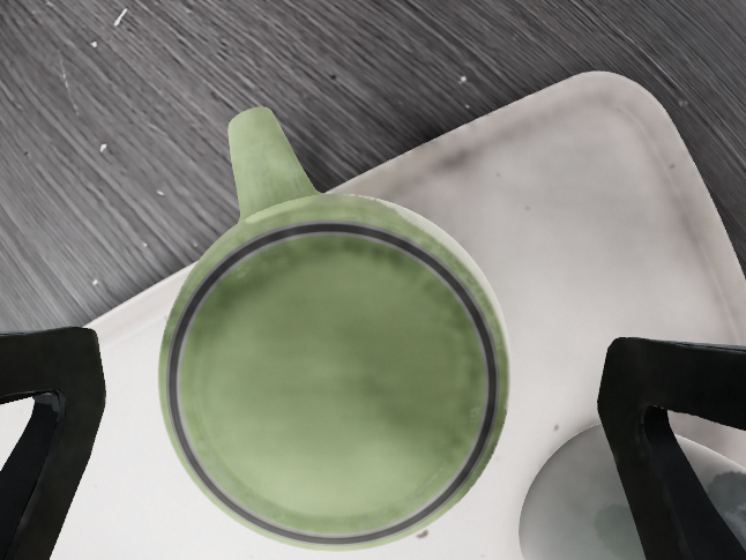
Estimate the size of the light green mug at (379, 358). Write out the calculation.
Actual size ≈ 5.6 cm
Endpoints: (176, 294), (509, 399)
Size in pixels = sqrt((509 - 176)^2 + (399 - 294)^2) = 349 px
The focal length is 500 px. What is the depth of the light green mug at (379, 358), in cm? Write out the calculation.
Distance = focal length * actual size / size in pixels = 500 * 5.6 / 349 = 8.0 cm
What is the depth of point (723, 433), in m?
0.176
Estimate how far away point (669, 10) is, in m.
0.197
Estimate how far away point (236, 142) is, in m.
0.109
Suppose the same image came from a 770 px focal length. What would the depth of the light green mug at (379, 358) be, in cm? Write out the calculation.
Distance = focal length * actual size / size in pixels = 770 * 5.6 / 349 = 12.4 cm
